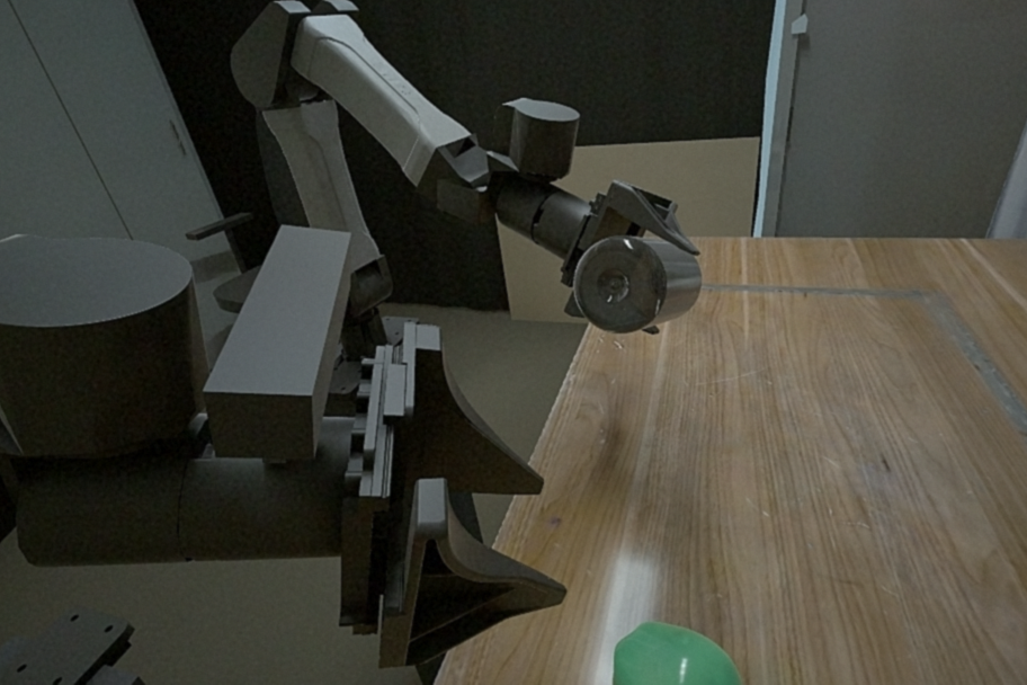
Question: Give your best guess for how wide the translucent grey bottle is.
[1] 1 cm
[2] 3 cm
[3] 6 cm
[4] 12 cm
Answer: [3] 6 cm

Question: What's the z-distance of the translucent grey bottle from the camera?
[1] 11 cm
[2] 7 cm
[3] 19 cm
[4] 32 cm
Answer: [4] 32 cm

